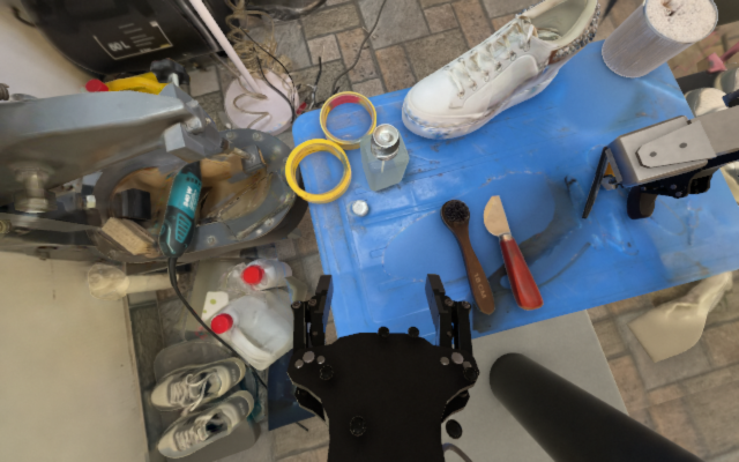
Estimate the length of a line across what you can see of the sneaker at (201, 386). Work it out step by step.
Real size ≈ 28.5 cm
Endpoints: (151, 397), (243, 377)
Size in the image = √((243 - 151)² + (397 - 377)²) = 94 px
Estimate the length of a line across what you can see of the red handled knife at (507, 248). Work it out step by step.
Real size ≈ 16.7 cm
Endpoints: (488, 201), (532, 309)
Size in the image = √((532 - 488)² + (309 - 201)²) = 117 px
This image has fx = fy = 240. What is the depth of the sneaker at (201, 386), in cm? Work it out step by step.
Distance from the camera = focal length · real size / size in the image = 240 · 28.5 / 94 = 72.8 cm
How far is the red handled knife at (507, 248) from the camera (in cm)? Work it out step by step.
Distance from the camera = focal length · real size / size in the image = 240 · 16.7 / 117 = 34.3 cm
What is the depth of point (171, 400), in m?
0.73
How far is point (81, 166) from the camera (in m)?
0.31
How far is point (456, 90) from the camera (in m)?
0.35
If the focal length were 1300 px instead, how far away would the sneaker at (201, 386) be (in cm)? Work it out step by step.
Distance from the camera = focal length · real size / size in the image = 1300 · 28.5 / 94 = 394.1 cm
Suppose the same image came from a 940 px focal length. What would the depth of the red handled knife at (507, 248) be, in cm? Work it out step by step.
Distance from the camera = focal length · real size / size in the image = 940 · 16.7 / 117 = 134.2 cm
